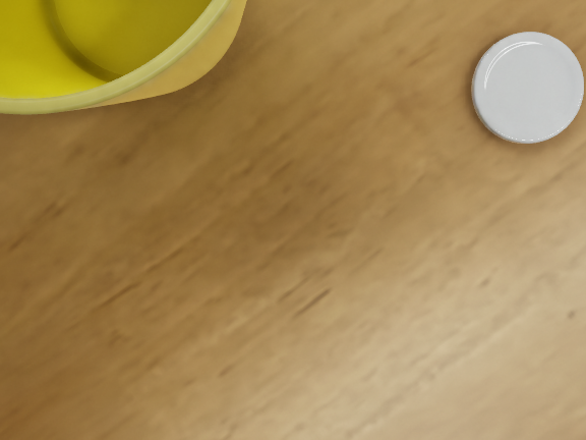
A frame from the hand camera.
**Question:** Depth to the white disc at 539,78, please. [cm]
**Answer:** 18.7 centimeters

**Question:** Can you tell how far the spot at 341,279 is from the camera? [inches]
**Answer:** 7.7 inches

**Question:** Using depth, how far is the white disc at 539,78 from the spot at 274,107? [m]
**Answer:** 0.071 meters

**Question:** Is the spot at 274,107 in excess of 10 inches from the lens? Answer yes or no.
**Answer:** No

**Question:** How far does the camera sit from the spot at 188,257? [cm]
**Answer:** 19.5 centimeters

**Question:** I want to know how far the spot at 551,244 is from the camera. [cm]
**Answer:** 19.4 centimeters

